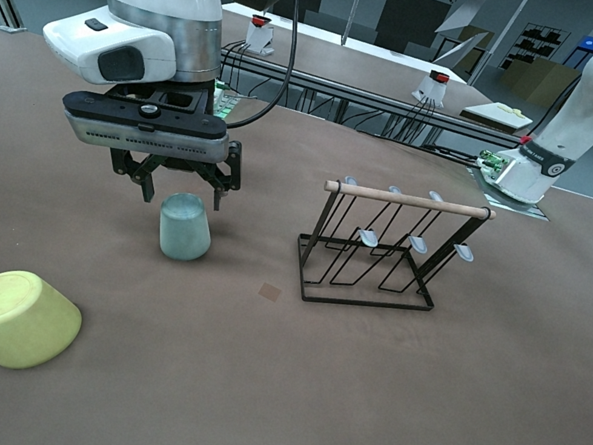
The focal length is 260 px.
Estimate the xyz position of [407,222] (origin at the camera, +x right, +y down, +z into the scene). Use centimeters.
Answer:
(26.2, 0.0, 61.1)

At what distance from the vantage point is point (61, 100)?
0.623 metres

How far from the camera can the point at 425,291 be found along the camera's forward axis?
458 millimetres

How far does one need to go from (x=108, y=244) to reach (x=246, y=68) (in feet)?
4.283

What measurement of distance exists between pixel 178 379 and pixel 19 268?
10.28 inches

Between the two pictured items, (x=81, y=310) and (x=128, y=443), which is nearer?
(x=128, y=443)

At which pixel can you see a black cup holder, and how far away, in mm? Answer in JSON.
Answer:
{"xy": [480, 215], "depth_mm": 362}

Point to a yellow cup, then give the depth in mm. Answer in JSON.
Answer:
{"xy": [17, 320], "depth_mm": 228}

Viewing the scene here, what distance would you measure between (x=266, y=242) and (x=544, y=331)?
1.725 feet

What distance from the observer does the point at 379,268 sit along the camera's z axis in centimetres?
48.4

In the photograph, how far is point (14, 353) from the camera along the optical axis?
0.803 ft

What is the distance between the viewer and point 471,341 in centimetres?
42.1

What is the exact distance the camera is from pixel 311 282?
0.410 m

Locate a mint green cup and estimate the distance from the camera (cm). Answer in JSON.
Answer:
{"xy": [185, 222], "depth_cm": 35.3}

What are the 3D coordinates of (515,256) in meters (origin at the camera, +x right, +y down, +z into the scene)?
(0.518, 0.080, 0.617)

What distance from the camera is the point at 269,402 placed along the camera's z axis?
0.296m

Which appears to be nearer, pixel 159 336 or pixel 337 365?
pixel 159 336

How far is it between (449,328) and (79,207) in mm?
641

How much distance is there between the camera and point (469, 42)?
133.0cm

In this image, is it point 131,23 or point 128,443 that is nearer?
point 131,23
